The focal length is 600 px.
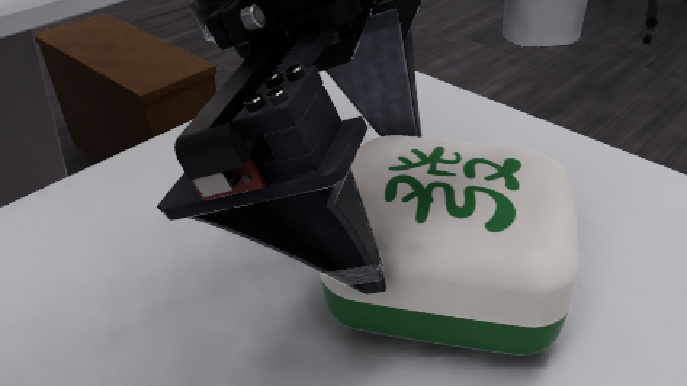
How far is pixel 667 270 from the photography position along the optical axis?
0.929 feet

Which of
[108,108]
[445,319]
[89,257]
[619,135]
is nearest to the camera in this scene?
[445,319]

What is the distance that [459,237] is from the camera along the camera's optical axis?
0.722 ft

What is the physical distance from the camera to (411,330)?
0.785 ft

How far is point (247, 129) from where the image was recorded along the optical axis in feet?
0.51

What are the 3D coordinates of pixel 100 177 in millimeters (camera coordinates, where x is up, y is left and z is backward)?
(9, 137, -354)

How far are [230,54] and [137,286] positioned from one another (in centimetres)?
182.4

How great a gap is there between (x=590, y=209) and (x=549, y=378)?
11.7cm

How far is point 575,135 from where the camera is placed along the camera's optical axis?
380 mm

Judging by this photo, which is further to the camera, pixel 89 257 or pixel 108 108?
pixel 108 108

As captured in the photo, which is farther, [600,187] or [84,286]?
[600,187]

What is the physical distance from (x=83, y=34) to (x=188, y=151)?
142.1 cm

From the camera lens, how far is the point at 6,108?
52.0 centimetres

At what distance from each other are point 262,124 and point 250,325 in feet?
0.45

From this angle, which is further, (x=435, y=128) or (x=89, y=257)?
(x=435, y=128)

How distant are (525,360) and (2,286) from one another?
236mm

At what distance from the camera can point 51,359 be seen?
256mm

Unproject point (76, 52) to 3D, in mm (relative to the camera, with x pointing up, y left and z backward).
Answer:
(301, 570, -1335)

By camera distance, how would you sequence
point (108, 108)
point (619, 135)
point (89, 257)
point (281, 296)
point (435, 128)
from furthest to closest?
point (619, 135), point (108, 108), point (435, 128), point (89, 257), point (281, 296)

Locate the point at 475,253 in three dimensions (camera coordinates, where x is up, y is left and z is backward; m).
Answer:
(-0.022, -0.048, -0.216)

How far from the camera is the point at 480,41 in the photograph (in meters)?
2.08

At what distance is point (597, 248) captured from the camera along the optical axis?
0.974 ft

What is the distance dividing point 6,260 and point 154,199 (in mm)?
74
